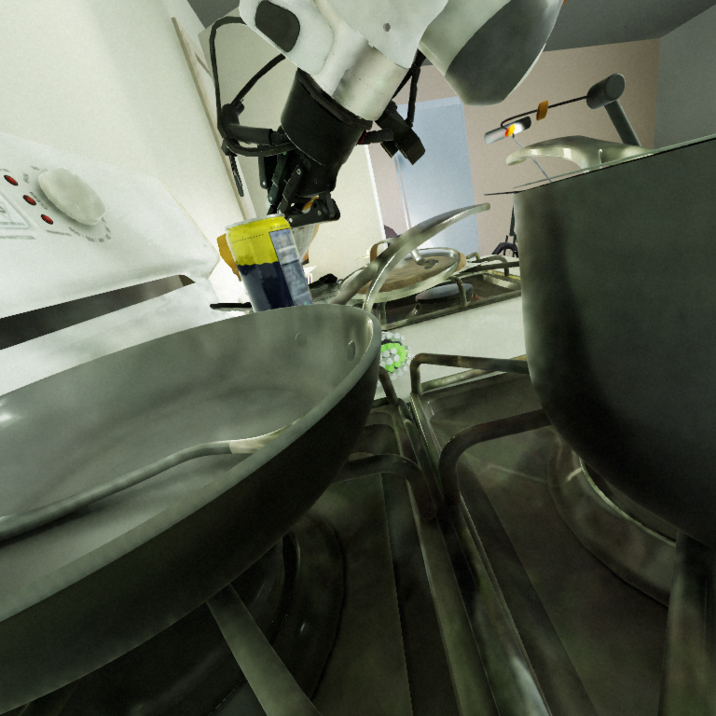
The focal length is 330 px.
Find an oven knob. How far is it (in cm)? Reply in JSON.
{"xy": [88, 211], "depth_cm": 32.5}
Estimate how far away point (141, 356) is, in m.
0.216
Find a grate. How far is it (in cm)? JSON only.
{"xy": [488, 656], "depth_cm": 9.2}
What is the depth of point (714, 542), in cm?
6.6
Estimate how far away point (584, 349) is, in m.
0.075
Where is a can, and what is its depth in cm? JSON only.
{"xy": [268, 248], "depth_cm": 28.1}
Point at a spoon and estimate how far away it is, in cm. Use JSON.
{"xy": [1, 525], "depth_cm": 12.6}
